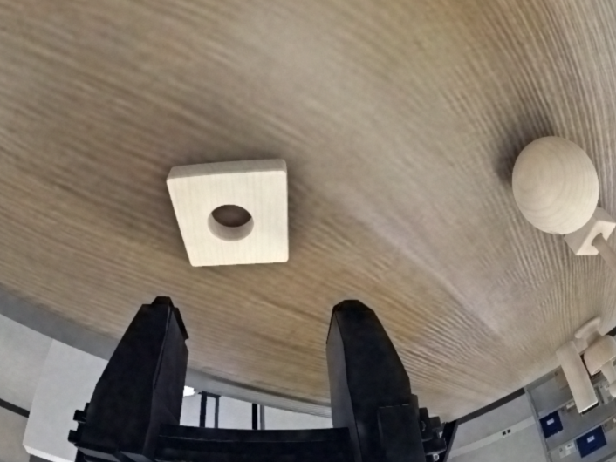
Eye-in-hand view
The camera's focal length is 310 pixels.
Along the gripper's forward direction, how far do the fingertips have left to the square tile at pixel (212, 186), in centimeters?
About 3.5 cm.

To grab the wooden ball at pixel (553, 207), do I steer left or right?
Right, judging by the image.

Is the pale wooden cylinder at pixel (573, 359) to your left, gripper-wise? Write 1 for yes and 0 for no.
0

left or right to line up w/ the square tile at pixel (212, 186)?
Confirmed: left.

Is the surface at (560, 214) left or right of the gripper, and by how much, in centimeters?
Best guess: 11.1 cm right.

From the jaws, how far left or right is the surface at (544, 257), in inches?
Around 7.2 in right.

